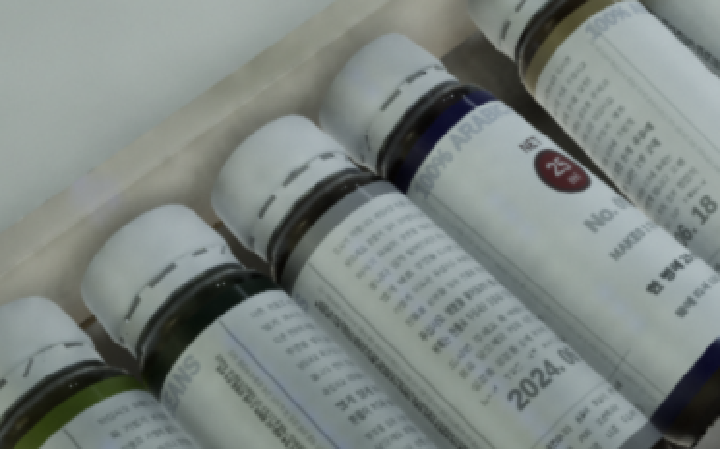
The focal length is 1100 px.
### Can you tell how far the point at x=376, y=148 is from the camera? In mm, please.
175 millimeters

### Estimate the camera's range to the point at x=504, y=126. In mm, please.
168 millimeters

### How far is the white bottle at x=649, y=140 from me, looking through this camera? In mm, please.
170 millimeters

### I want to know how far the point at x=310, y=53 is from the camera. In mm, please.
172 millimeters

